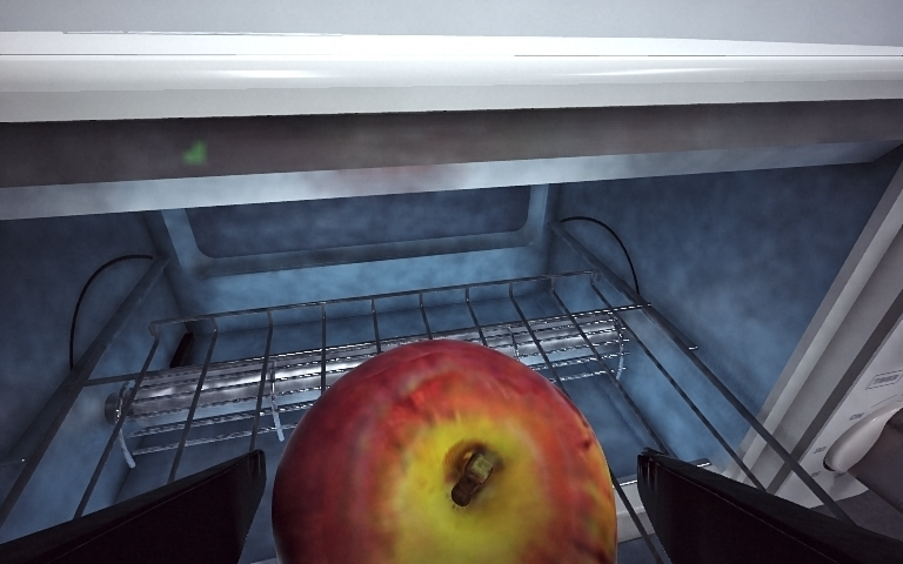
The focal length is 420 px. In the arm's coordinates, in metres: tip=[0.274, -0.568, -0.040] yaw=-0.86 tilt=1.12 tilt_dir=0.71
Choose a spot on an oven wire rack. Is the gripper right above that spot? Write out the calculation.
Oven wire rack: pixel (139, 377)
Spot straight below the gripper: (445, 536)
Error right in the picture ≈ -0.119 m
Error up in the picture ≈ 0.055 m
Picture right, in the arm's axes = (cos(yaw), sin(yaw)) = (cos(-0.86), sin(-0.86)) = (0.652, -0.758)
Picture up, in the arm's axes = (-sin(yaw), cos(yaw)) = (0.758, 0.652)
Move = error right × picture right + error up × picture up = -0.119 × (0.652, -0.758) + 0.055 × (0.758, 0.652) = (-0.036, 0.126) m
Target = tip + move = (0.274, -0.568) + (-0.036, 0.126) = (0.238, -0.442) m
Distance to move = √((-0.036)² + 0.126²) = 0.131 m
Lined up (within 0.02 m)? 0.131 ≥ 0.02, so no
